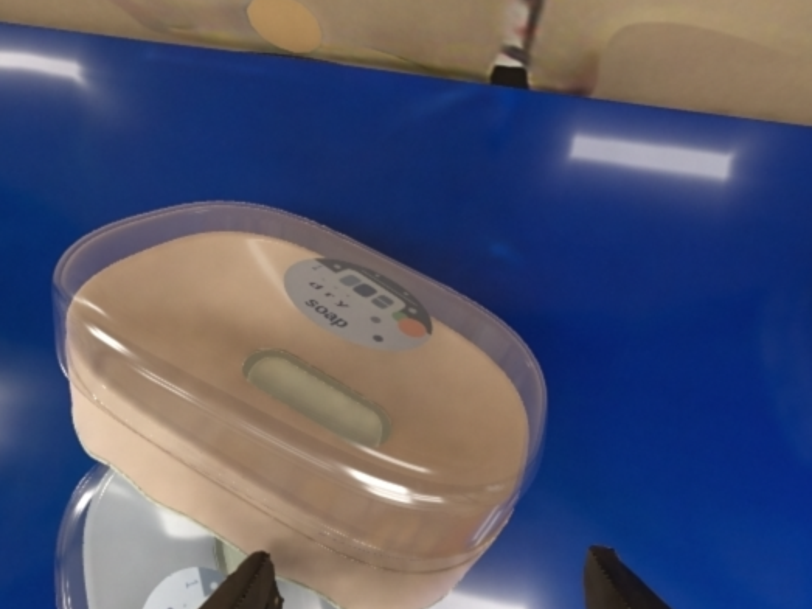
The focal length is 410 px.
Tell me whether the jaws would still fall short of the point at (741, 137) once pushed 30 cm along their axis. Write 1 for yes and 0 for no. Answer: 0
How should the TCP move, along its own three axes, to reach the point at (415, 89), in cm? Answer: left by 0.5 cm, then up by 11.6 cm, then forward by 23.0 cm
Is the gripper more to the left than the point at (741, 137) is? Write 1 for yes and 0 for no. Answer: 1
